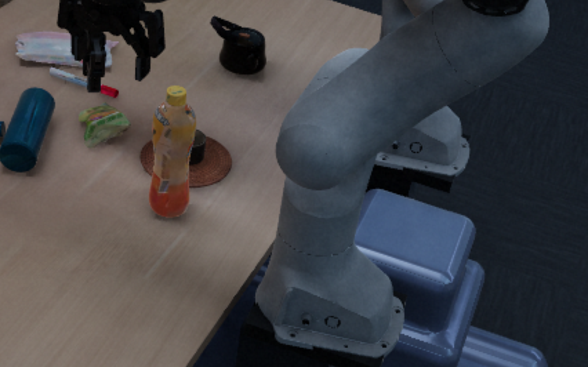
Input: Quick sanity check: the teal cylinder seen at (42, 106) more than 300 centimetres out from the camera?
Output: no
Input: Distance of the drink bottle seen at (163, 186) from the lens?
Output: around 159 centimetres
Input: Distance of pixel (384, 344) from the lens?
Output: around 143 centimetres
